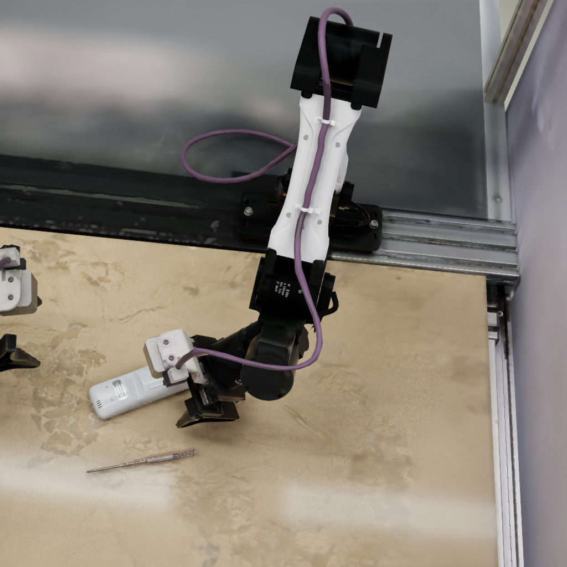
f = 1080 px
Q: Is the spot at pixel [335, 125] nearer the camera than the spot at pixel [32, 469], or is it the reverse?
A) the spot at pixel [335, 125]
B) the spot at pixel [32, 469]
A: A) the spot at pixel [335, 125]
Q: depth from camera for the white remote control at [118, 395]
A) 2 ft
B) 1 ft
C) 4 ft
A: C) 4 ft
Q: At what distance from the camera does the spot at pixel [212, 0] appear?
A) 3 ft
B) 6 ft
A: B) 6 ft
Q: depth check: the spot at pixel [117, 549] beyond the spot at pixel [105, 107]?
A) No
B) Yes
A: A) No
Q: Depth to the spot at pixel [284, 466], please.
A) 13 ft
B) 4 ft
C) 7 ft
D) 22 ft
A: B) 4 ft
Q: Along the viewing direction, how far away is the spot at pixel [383, 64]?
A) 4 ft
B) 21 ft
C) 7 ft
D) 12 ft
A: A) 4 ft
